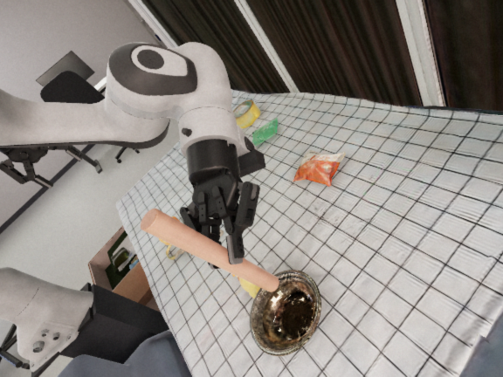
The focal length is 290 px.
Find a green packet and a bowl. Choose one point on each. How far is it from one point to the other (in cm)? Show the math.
Green packet: at (260, 138), depth ≈ 90.3 cm
Bowl: at (294, 318), depth ≈ 48.9 cm
Offset across the image ≈ 38.7 cm
Depth offset = 90.3 - 48.9 = 41.4 cm
Total distance = √(offset across the image² + depth offset²) = √(38.7² + 41.4²) = 56.7 cm
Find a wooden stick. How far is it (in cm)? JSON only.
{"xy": [213, 254], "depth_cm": 36.0}
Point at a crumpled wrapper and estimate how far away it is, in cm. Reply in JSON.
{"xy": [318, 162], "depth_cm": 65.2}
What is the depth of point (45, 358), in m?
0.780
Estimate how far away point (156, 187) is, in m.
1.114
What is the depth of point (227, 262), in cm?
37.8
